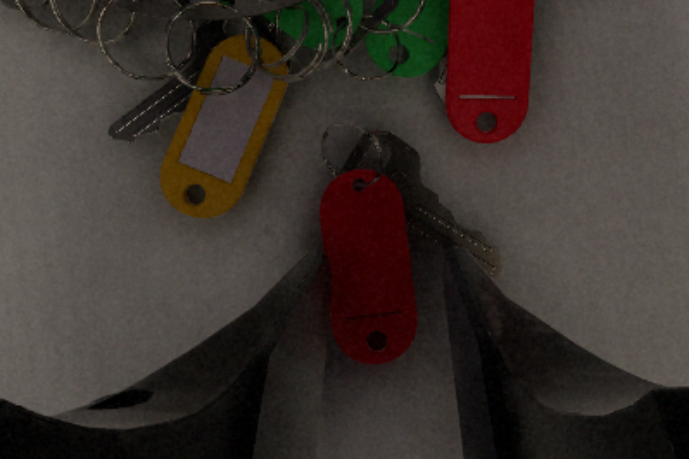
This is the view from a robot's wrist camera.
* **lateral move to align with the point at [294, 16]:** Left: 2.2 cm
* **the point at [653, 97] side-to-side offset relative to the gripper:** Right: 7.3 cm
* **forward TCP travel left to the red key tag at [396, 194]:** 1.7 cm
* **the point at [294, 16] ahead of fingertips along the approach axis:** 5.2 cm
* **TCP lateral offset to the red key tag at [396, 194]:** Right: 0.3 cm
